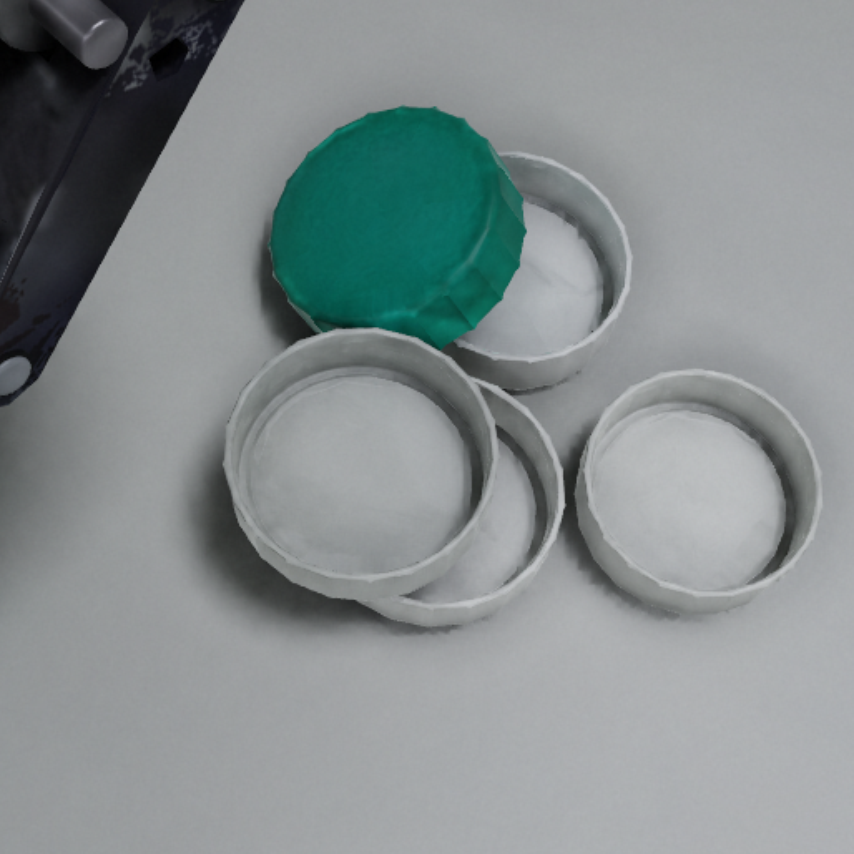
### width of the white cap at 369,416? Report lengths in cm.
Around 4.0 cm, I'd say.

